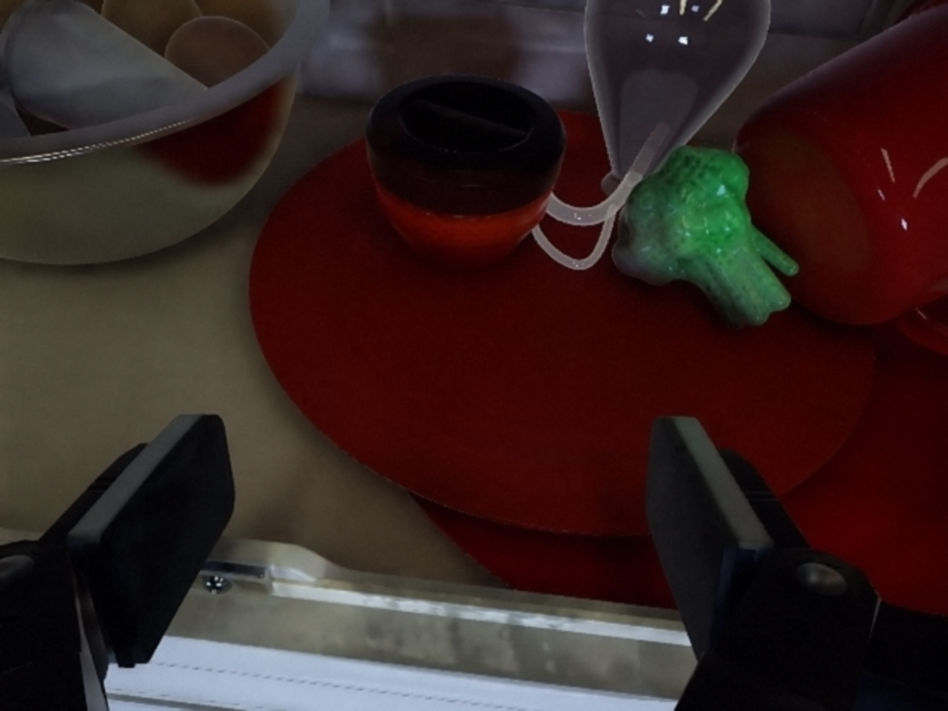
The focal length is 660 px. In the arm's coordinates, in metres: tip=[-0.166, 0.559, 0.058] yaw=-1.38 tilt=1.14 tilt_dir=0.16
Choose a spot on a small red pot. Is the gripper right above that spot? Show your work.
Small red pot: at (480, 240)
Going straight down, the gripper lands at: (434, 568)
Offset right in the picture ≈ 0.011 m
Offset up in the picture ≈ 0.104 m
Picture right, in the arm's axes = (cos(yaw), sin(yaw)) = (cos(-1.38), sin(-1.38)) = (0.190, -0.982)
Picture up, in the arm's axes = (-sin(yaw), cos(yaw)) = (0.982, 0.190)
Move = offset right · picture right + offset up · picture up = 0.011 · (0.190, -0.982) + 0.104 · (0.982, 0.190) = (0.104, 0.009) m
New position = tip + move = (-0.166, 0.559) + (0.104, 0.009) = (-0.062, 0.568) m
Distance to move = √(0.104² + 0.009²) = 0.104 m
Lined up (within 0.02 m)? 0.104 ≥ 0.02, so no
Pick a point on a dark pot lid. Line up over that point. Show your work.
Dark pot lid: at (501, 138)
Going straight down, the gripper lands at: (434, 568)
Offset right in the picture ≈ 0.016 m
Offset up in the picture ≈ 0.125 m
Picture right, in the arm's axes = (cos(yaw), sin(yaw)) = (cos(-1.38), sin(-1.38)) = (0.190, -0.982)
Picture up, in the arm's axes = (-sin(yaw), cos(yaw)) = (0.982, 0.190)
Move = offset right · picture right + offset up · picture up = 0.016 · (0.190, -0.982) + 0.125 · (0.982, 0.190) = (0.126, 0.008) m
New position = tip + move = (-0.166, 0.559) + (0.126, 0.008) = (-0.040, 0.567) m
Distance to move = √(0.126² + 0.008²) = 0.126 m
Already lined up (within 0.02 m)? 0.126 ≥ 0.02, so no
